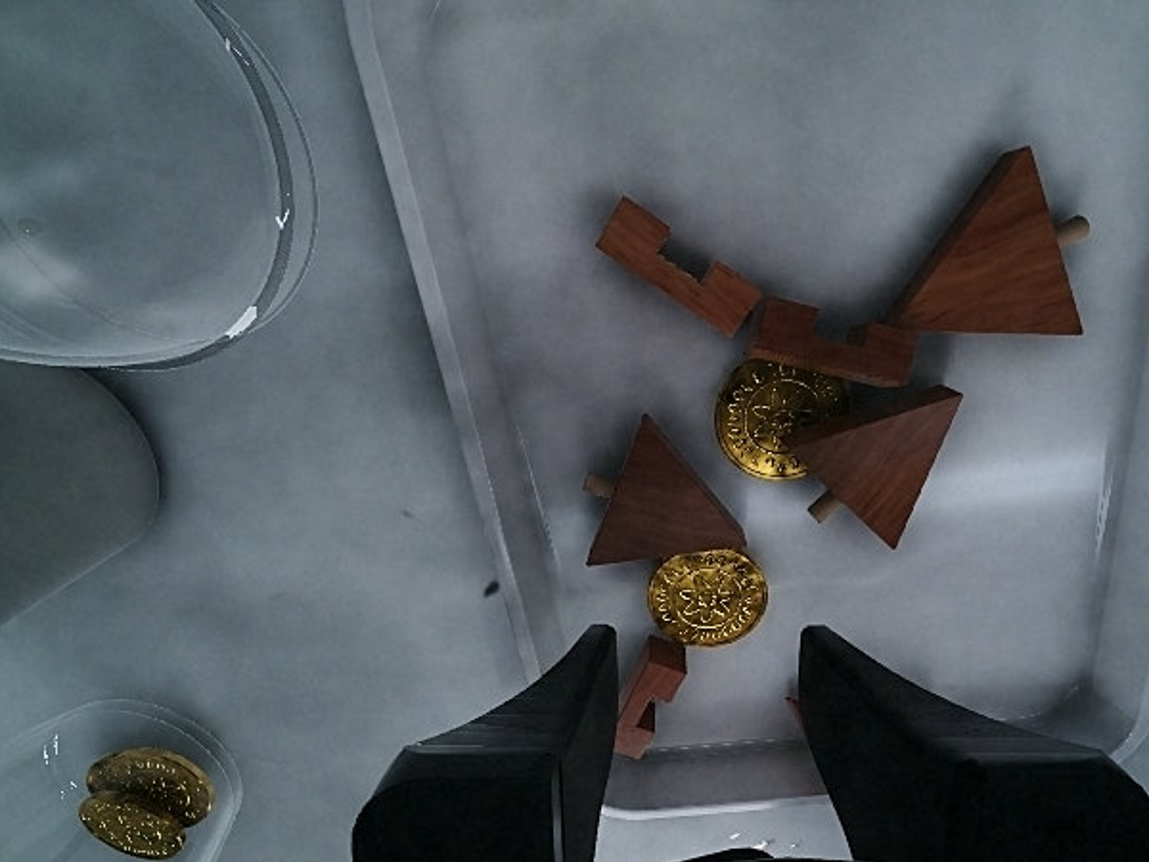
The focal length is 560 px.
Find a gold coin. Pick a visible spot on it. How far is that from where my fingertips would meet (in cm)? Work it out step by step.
Where the fingertips would meet: pixel (707, 667), depth ~ 13.7 cm
Gold coin: pixel (698, 583), depth ~ 15.9 cm
Ahead = object depth - fingertip depth = 15.9 - 13.7 = 2.2 cm
Right of the fingertips ~ -0.1 cm
Down from the fingertips ~ -1.6 cm
Straight-line distance = sqrt(ahead**2 + right**2 + down**2) = sqrt(2.2**2 + (-0.1)**2 + (-1.6)**2) = 2.7 cm
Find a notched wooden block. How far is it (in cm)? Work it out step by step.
Position in the image: (881, 362)
Edges: (750, 323), (911, 363)
Span in the image = sqrt((911 - 750)**2 + (363 - 323)**2) = 166 px
Real span ~ 3.7 cm
Depth = focal length * real span / span in the image = 560 * 3.7 / 166 = 12.5 cm
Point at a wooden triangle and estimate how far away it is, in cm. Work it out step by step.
Position in the image: (883, 487)
Edges: (816, 424), (928, 474)
Span in the image = sqrt((928 - 816)**2 + (474 - 424)**2) = 123 px
Real span ~ 3.1 cm
Depth = focal length * real span / span in the image = 560 * 3.1 / 123 = 14.1 cm
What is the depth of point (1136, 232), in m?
0.127
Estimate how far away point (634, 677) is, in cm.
16.5
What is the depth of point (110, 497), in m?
0.139
